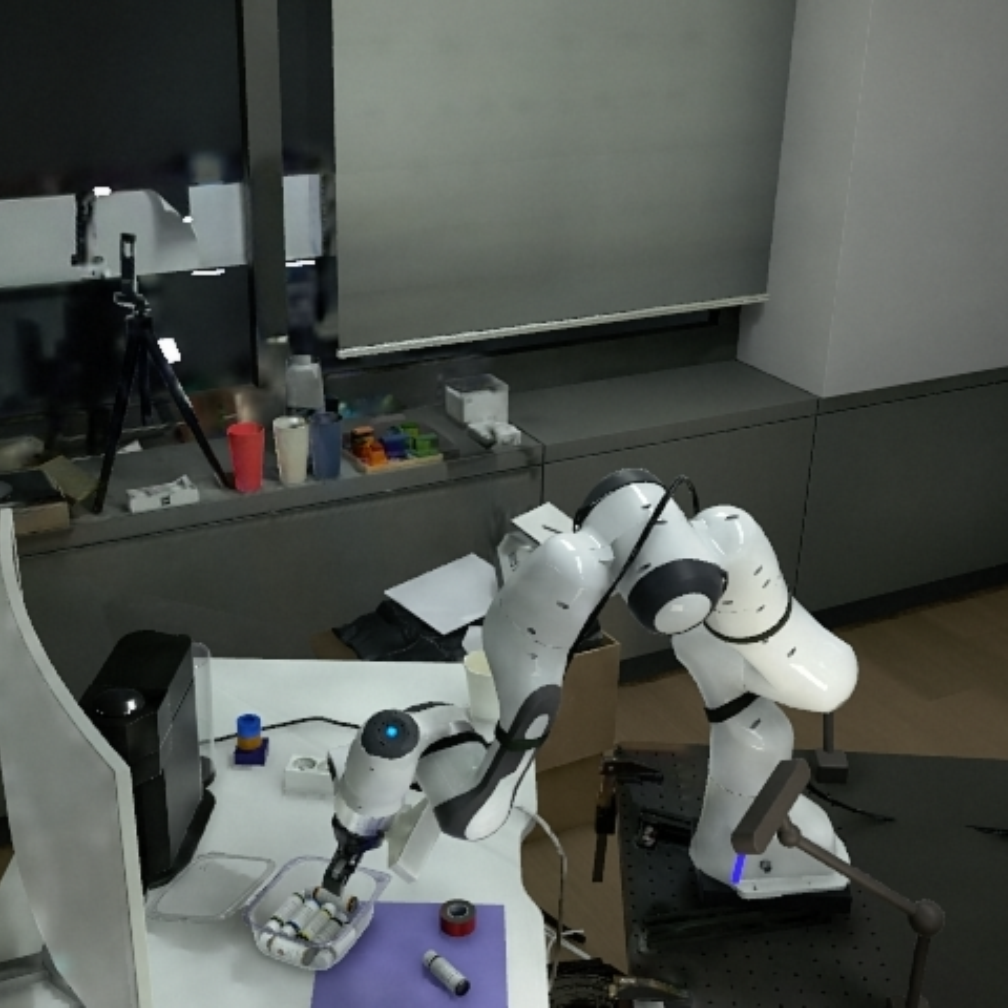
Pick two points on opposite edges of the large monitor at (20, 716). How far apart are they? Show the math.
Physical size ≈ 64.3 cm
Endpoints: (0, 508), (47, 980)
Size in pixels = √((47 - 0)² + (980 - 508)²) = 474 px
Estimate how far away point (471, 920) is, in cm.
197.8
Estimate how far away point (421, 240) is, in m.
3.569
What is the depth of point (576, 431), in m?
3.722
